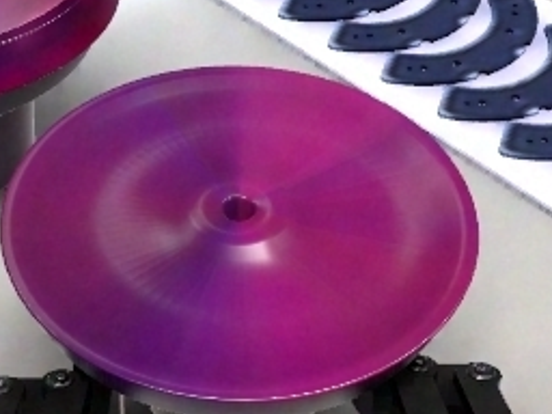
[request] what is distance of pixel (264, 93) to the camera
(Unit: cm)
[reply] 20.2 centimeters
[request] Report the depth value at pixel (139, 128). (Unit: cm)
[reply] 19.3 centimeters
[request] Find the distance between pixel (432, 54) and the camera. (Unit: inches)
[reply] 11.6 inches
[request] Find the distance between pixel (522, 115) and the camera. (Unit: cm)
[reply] 27.7 centimeters
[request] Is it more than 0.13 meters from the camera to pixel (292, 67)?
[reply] Yes
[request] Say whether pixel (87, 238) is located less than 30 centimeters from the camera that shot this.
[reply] Yes
